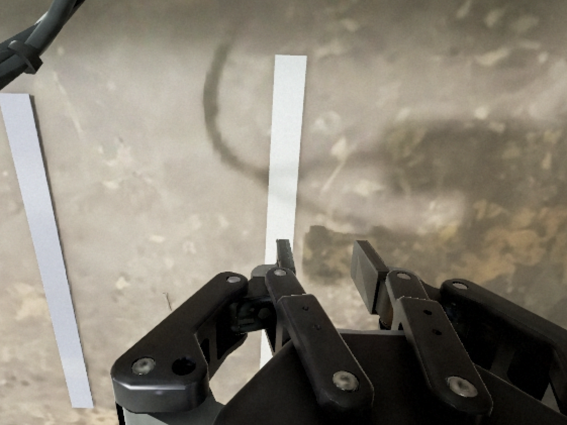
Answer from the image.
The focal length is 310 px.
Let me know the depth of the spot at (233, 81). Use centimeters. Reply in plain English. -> It's about 18.7 centimeters away.
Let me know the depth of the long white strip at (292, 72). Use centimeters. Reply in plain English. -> It's about 18.5 centimeters away.
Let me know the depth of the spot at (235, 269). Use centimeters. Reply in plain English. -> It's about 22.4 centimeters away.
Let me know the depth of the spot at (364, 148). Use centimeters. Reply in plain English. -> It's about 20.4 centimeters away.
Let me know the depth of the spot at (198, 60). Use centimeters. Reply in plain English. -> It's about 18.2 centimeters away.
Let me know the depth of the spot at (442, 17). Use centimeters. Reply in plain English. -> It's about 18.5 centimeters away.
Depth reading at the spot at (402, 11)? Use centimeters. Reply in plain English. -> About 18.3 centimeters from the camera.
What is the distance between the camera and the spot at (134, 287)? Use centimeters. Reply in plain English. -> It's 22.4 centimeters away.
